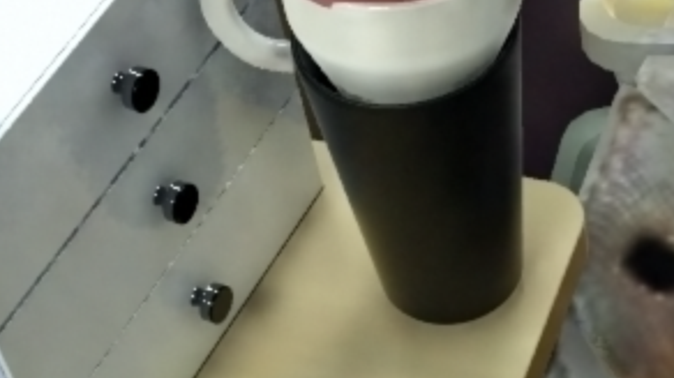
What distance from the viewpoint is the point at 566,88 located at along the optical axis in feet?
4.493

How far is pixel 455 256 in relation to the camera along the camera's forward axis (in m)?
0.652

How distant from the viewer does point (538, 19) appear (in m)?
1.420

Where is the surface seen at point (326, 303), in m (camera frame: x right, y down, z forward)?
(-0.004, 0.041, 0.703)

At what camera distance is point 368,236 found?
0.662m

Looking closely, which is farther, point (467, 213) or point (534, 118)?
point (534, 118)

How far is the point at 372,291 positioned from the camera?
2.305 ft

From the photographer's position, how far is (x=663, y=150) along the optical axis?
120.3cm

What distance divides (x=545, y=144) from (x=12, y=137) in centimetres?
81.7

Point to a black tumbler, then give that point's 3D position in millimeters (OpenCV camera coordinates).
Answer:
[428,233], at (30, 15, 641)

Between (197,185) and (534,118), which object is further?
(534,118)

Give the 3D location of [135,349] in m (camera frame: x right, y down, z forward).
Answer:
(-0.066, 0.052, 0.647)

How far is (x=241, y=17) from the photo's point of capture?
0.650 metres

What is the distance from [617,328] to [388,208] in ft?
1.840

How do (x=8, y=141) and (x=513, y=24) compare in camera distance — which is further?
(x=513, y=24)

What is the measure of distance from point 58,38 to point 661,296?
0.662 m

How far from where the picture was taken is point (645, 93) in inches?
46.06

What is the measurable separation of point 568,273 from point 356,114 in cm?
13.9
